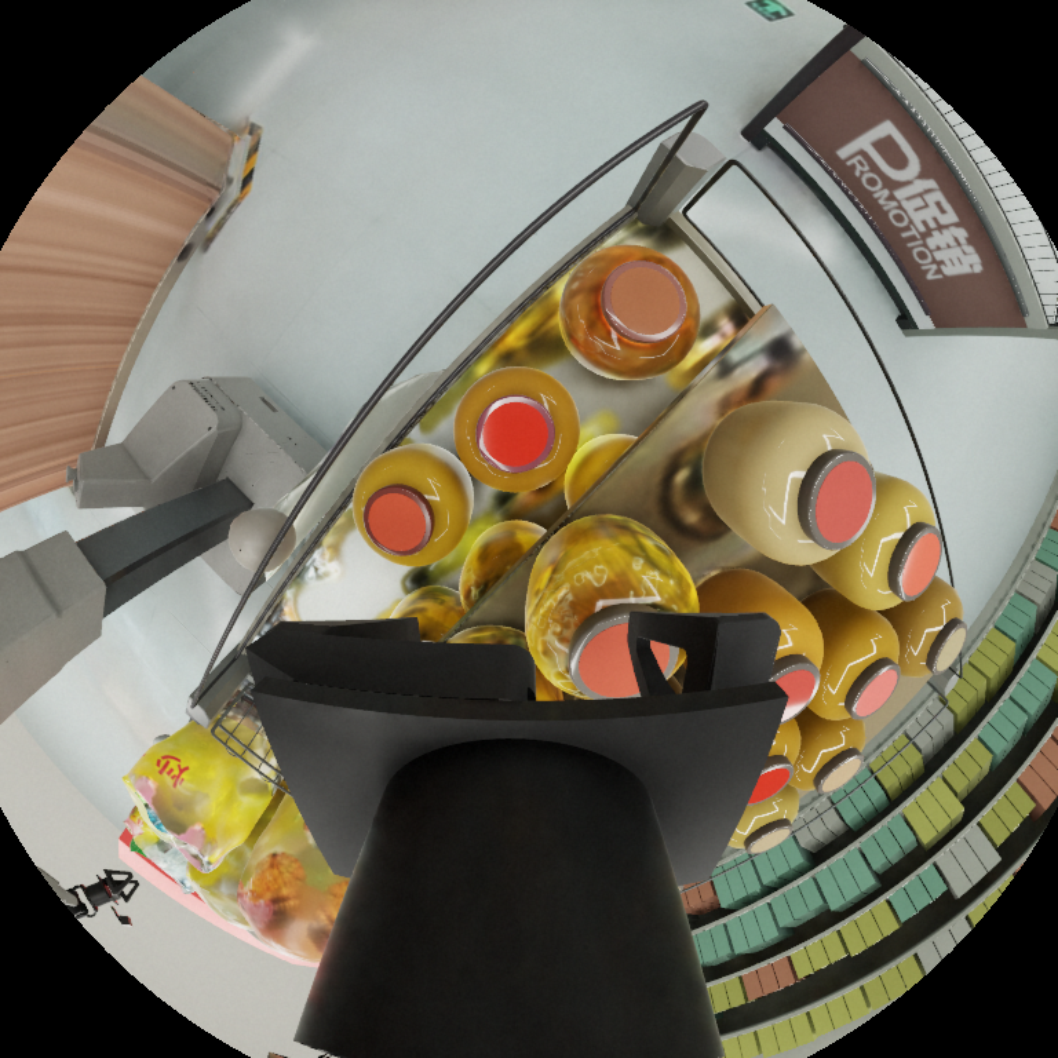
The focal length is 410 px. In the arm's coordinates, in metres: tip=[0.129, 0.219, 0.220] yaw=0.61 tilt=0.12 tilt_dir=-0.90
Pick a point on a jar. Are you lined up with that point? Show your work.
Jar: at (818, 498)
Where the gripper would land: (524, 491)
Offset right in the picture ≈ 0.184 m
Offset up in the picture ≈ 0.046 m
Picture right, in the arm's axes = (cos(yaw), sin(yaw)) = (cos(0.61), sin(0.61)) = (0.820, 0.573)
Picture up, in the arm's axes = (-sin(yaw), cos(yaw)) = (-0.573, 0.820)
Move = offset right · picture right + offset up · picture up = 0.184 · (0.820, 0.573) + 0.046 · (-0.573, 0.820) = (0.125, 0.143) m
Target = tip + move = (0.129, 0.219) + (0.125, 0.143) = (0.254, 0.362) m
Distance to move = √(0.125² + 0.143²) = 0.190 m
Lined up (within 0.02 m)? 0.190 ≥ 0.02, so no
